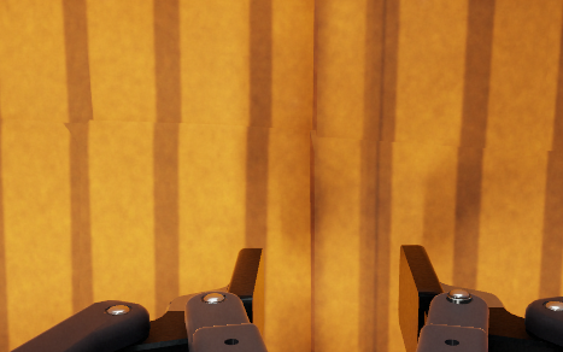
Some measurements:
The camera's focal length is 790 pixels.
Operator: At what distance from the camera does point [367, 93] appear? Answer in a sentence.
Robot: It's roughly 22.1 centimetres from the lens.
Operator: I'd like to know the distance between point [339, 258] and point [397, 183]. Answer in a sentence.
Robot: It comes to 2.8 centimetres.
Operator: I want to know how far point [367, 93] is from point [463, 136]. Tell me briefly.
Robot: 3.0 centimetres or so.
Operator: What distance separates point [397, 183] from the camera? Tell me briefly.
Robot: Approximately 22.5 centimetres.
Operator: Compute the depth of point [164, 340] in camera coordinates. Answer in a sentence.
Robot: It's roughly 15.7 centimetres from the lens.
Operator: Can you tell if point [215, 298] is more than 9 centimetres away from the camera?
Robot: yes
